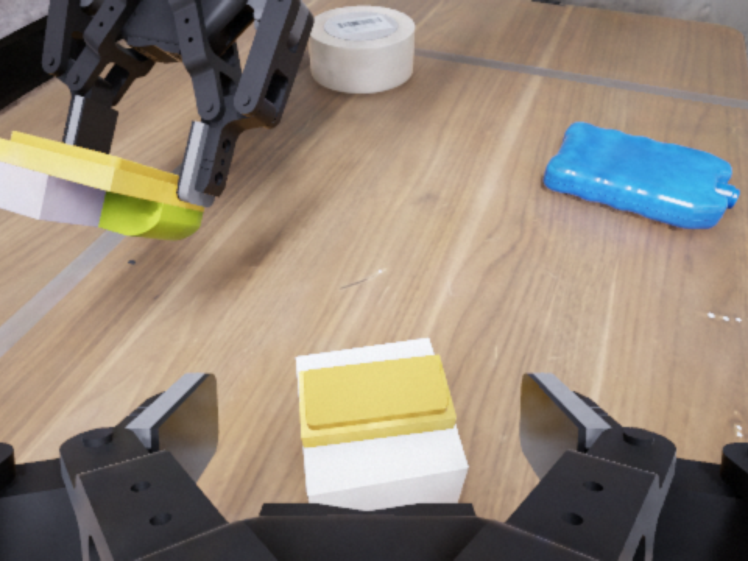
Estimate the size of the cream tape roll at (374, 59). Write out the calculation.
Physical size: about 11.4 cm
Edges: (308, 49), (414, 49)
Size in the image = 414 - 308 = 106 px
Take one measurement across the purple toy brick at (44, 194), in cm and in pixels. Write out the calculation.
Physical size: about 1.9 cm
Edges: (38, 219), (50, 176)
Size in the image = sqrt((50 - 38)^2 + (219 - 176)^2) = 45 px
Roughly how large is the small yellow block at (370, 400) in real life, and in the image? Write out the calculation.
Physical size: about 6.3 cm
Edges: (299, 410), (448, 390)
Size in the image = sqrt((448 - 299)^2 + (410 - 390)^2) = 150 px
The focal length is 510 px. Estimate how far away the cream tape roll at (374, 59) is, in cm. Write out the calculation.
Depth = focal length * physical size / size in the image = 510 * 11.4 / 106 = 54.8 cm
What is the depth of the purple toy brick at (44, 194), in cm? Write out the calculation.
Depth = focal length * physical size / size in the image = 510 * 1.9 / 45 = 21.5 cm
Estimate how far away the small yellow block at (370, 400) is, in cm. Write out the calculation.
Depth = focal length * physical size / size in the image = 510 * 6.3 / 150 = 21.4 cm
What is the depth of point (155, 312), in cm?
35.0
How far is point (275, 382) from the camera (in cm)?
31.1
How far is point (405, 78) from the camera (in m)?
0.570
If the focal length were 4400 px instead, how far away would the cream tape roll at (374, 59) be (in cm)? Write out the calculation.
Depth = focal length * physical size / size in the image = 4400 * 11.4 / 106 = 473.2 cm
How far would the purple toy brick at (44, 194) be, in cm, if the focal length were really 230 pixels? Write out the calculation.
Depth = focal length * physical size / size in the image = 230 * 1.9 / 45 = 9.7 cm
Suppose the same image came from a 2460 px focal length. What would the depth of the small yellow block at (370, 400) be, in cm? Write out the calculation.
Depth = focal length * physical size / size in the image = 2460 * 6.3 / 150 = 103.3 cm
